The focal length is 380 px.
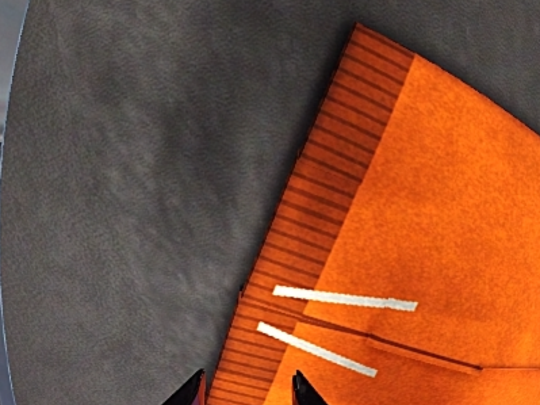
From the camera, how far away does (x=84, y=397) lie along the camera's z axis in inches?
7.67

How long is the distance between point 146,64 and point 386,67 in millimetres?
109

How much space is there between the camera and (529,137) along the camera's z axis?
16.9 cm

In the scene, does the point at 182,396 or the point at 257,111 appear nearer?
the point at 182,396

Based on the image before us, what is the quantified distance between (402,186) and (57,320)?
0.20 metres

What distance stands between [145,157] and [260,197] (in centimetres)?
5.7

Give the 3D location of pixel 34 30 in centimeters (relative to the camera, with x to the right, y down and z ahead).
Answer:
(-11.8, -8.8, 15.3)

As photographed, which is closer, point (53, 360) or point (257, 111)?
point (257, 111)

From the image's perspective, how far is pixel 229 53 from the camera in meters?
0.16

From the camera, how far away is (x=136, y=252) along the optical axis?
0.583 ft

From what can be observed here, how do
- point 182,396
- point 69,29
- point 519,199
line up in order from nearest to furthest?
point 182,396 < point 69,29 < point 519,199

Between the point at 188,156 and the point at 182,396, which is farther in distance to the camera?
the point at 188,156

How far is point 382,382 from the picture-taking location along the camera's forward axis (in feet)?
0.63

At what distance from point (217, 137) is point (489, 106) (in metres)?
0.14

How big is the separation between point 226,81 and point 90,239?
0.10 m

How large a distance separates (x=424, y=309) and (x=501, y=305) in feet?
0.17

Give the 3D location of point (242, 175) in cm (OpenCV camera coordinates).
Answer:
(-1.2, -1.2, 17.3)

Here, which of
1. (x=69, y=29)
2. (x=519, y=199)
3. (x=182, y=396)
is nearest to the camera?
(x=182, y=396)

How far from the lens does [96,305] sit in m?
0.18

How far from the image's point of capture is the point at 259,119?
6.61 inches

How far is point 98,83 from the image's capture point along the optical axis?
0.527 ft

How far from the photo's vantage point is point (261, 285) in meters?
0.18

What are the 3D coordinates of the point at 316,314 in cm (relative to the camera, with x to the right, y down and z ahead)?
(2.3, 5.6, 18.2)
